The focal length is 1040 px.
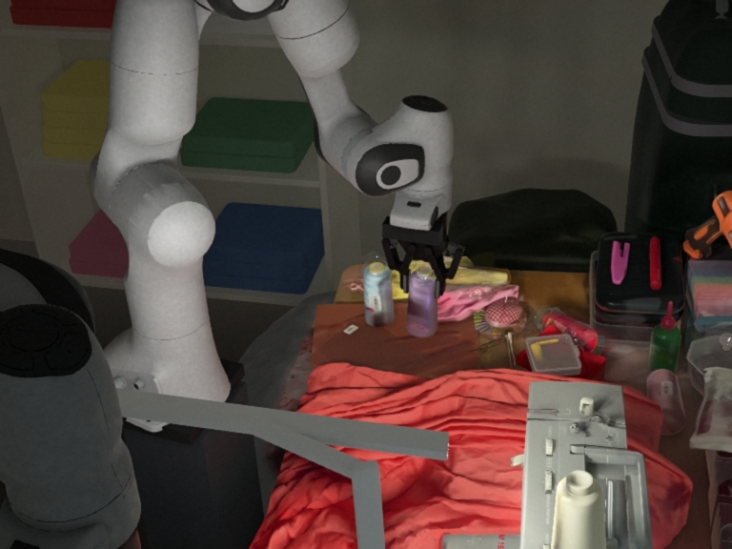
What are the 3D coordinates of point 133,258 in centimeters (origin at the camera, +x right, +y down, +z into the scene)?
(-30.5, -2.1, 137.0)

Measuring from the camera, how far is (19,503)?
2.352ft

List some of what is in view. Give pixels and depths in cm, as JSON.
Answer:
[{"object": "red checked pincushion", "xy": [514, 316], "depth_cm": 185.9}, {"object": "purple cylinder", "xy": [419, 278], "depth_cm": 171.7}, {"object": "green bottle", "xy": [664, 344], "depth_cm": 171.4}, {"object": "red cylinder", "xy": [589, 335], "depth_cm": 176.8}]

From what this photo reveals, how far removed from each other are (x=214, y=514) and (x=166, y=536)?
132 mm

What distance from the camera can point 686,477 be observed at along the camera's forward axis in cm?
144.4

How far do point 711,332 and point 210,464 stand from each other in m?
0.858

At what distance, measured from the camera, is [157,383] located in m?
1.490

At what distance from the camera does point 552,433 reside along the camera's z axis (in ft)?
4.004

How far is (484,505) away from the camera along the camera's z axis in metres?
1.389

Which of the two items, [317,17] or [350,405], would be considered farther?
[350,405]

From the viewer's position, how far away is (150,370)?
149.4cm

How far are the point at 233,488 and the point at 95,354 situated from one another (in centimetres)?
101.5

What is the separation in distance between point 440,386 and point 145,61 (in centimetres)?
67.7

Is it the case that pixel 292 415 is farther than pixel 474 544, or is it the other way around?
pixel 474 544

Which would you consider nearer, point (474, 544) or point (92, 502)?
point (92, 502)

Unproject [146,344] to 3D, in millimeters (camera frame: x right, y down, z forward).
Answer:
(-312, 99, 1481)

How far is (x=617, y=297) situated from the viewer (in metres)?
1.788

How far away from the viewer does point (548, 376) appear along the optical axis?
1637 mm
